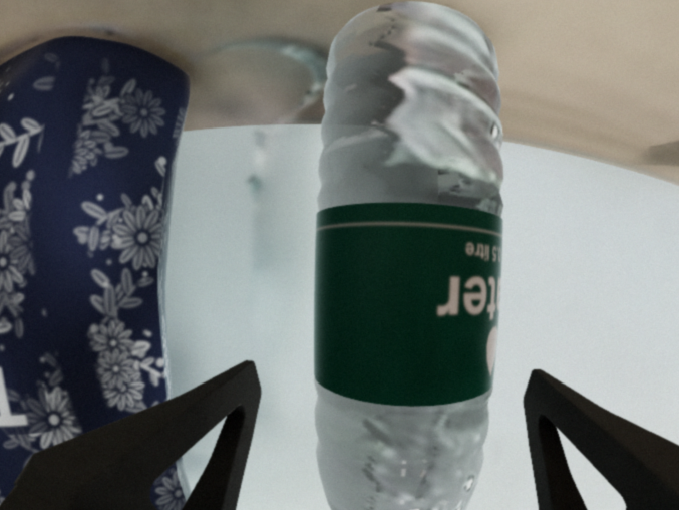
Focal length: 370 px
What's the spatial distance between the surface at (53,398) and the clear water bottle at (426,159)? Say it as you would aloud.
One hundred forty-four millimetres
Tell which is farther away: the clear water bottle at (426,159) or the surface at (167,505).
The surface at (167,505)
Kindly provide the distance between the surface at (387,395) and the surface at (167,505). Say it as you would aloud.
One hundred thirteen millimetres
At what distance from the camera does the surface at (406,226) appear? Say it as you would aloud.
Eighty-nine millimetres
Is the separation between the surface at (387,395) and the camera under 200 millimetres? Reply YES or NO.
YES
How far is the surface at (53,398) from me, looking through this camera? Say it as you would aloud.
Ninety-seven millimetres
